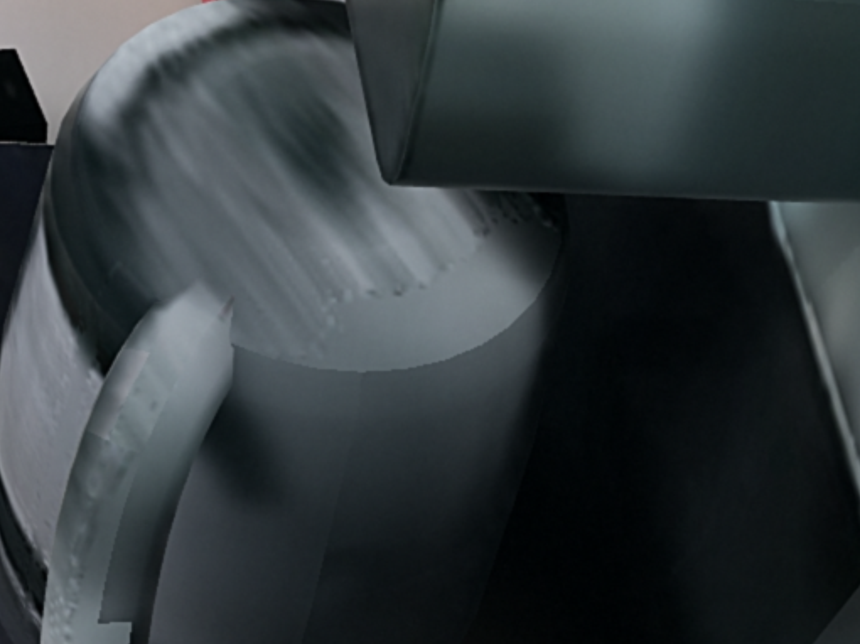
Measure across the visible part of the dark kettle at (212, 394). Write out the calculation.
Real size ~ 13.5 cm
Edge pixels: (0, 348), (527, 463)
Size in the image = sqrt((527 - 0)**2 + (463 - 348)**2) = 539 px
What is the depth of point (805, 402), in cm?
48.4
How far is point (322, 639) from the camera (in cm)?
50.2
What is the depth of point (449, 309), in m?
0.437
